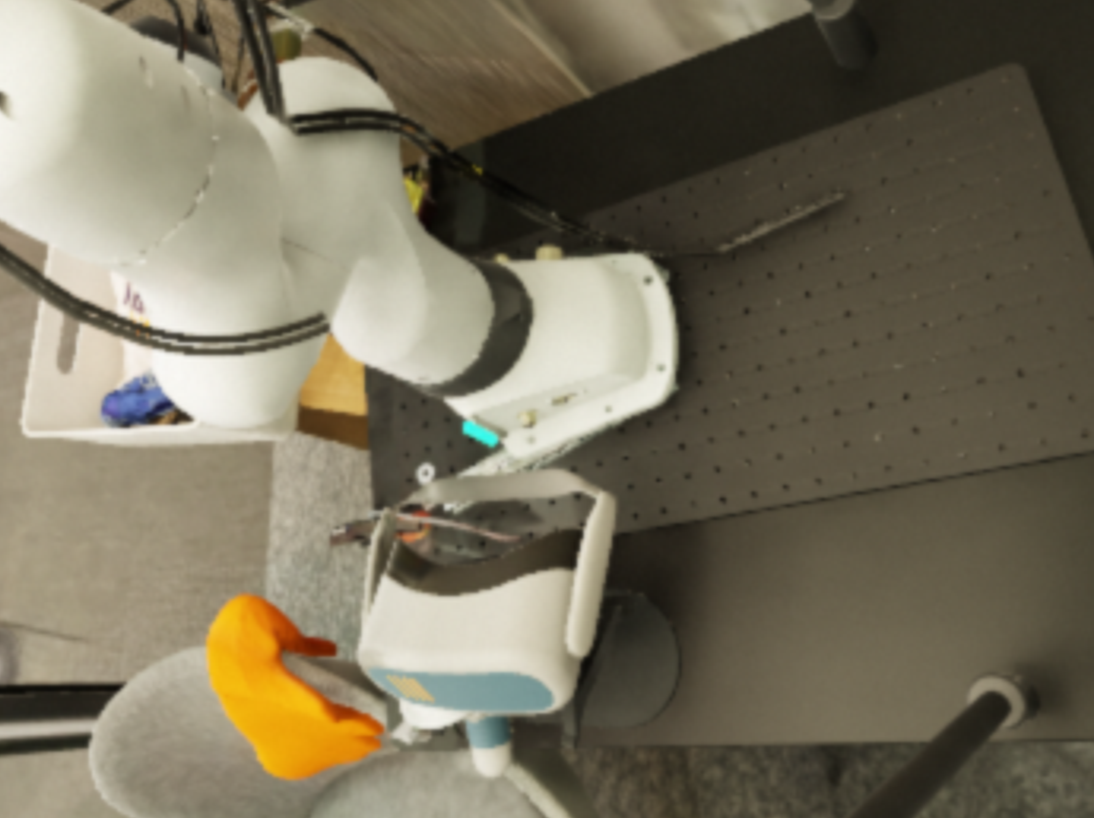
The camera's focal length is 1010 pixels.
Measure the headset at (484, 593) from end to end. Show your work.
True size ≈ 18.5 cm
Endpoints: (470, 712), (500, 472)
Apparent size = √((500 − 470)² + (712 − 472)²) = 242 px
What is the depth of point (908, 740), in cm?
71.6
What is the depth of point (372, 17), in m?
1.213
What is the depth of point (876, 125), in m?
0.831
